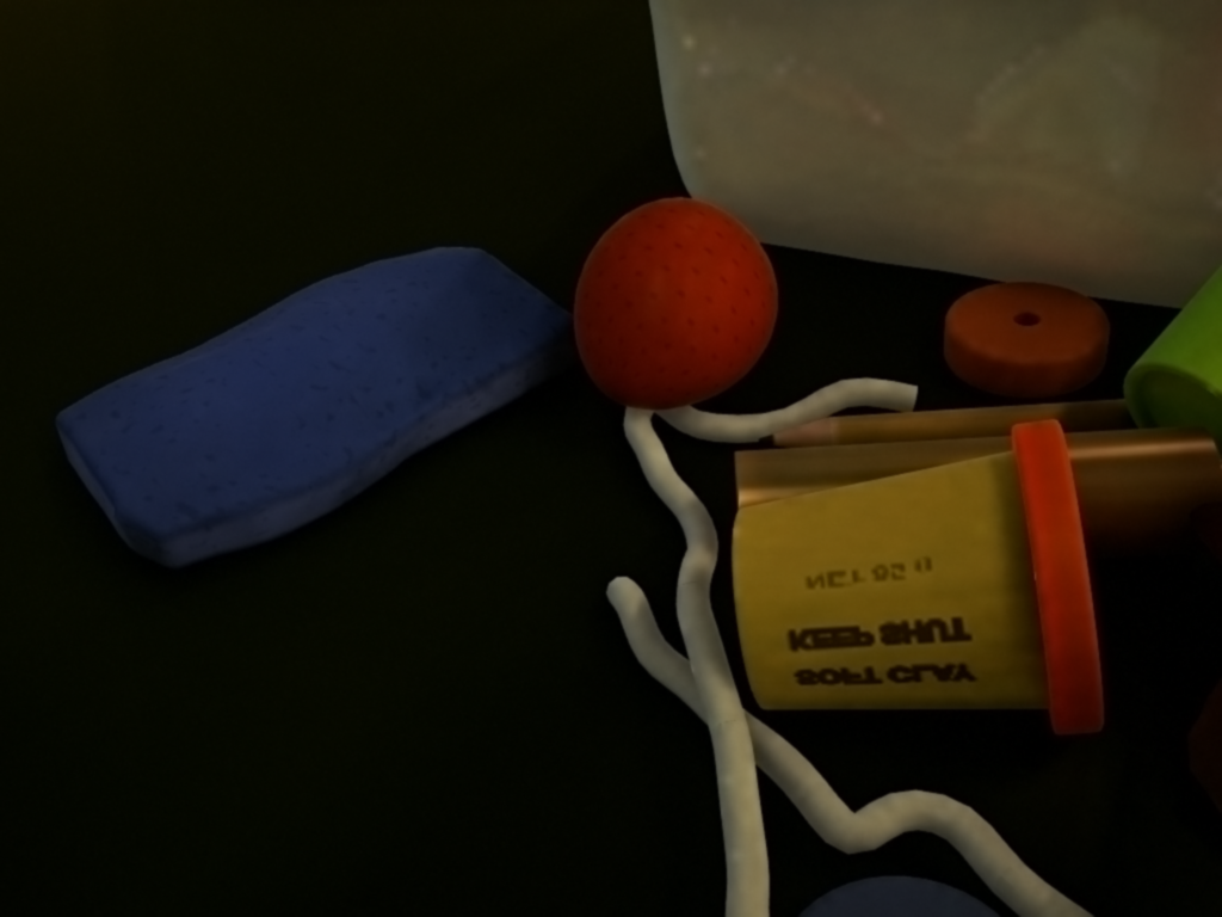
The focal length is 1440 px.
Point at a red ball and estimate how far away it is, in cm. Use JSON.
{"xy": [703, 315], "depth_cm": 31.0}
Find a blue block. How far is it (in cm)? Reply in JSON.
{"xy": [439, 327], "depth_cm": 34.6}
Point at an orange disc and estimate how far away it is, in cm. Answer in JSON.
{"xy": [1067, 344], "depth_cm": 32.3}
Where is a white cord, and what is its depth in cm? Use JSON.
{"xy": [781, 761], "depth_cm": 23.3}
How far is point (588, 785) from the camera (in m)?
0.246
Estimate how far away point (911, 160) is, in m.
0.338
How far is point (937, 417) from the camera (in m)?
0.310
